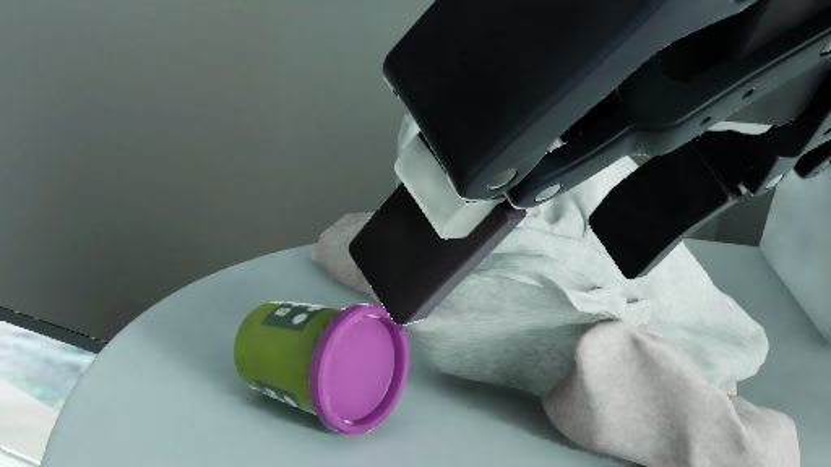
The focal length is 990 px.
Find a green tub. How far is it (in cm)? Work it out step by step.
Location: (258, 349)
Opposite edges: (270, 395), (295, 303)
Apparent size = sqrt((295 - 270)**2 + (395 - 303)**2) = 95 px
Actual size ~ 3.8 cm
Depth = focal length * actual size / apparent size = 990 * 3.8 / 95 = 39.6 cm
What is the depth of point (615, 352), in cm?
37.2
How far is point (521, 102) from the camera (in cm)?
14.2
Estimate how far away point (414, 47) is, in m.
0.153
